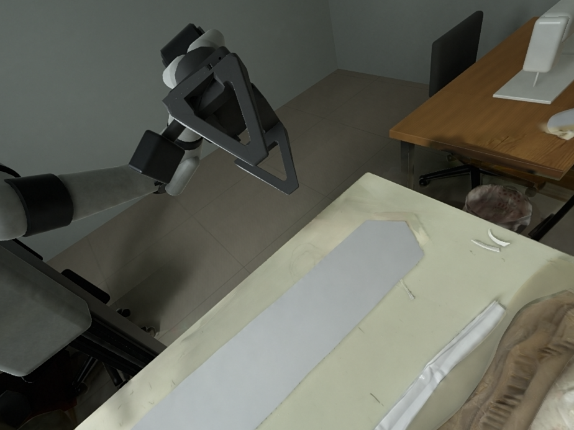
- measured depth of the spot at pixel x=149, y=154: 11.3 inches
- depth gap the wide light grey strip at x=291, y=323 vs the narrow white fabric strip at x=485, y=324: 3.4 inches
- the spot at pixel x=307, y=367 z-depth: 20.7 inches
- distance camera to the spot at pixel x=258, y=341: 22.8 inches
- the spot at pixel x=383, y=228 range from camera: 26.7 inches
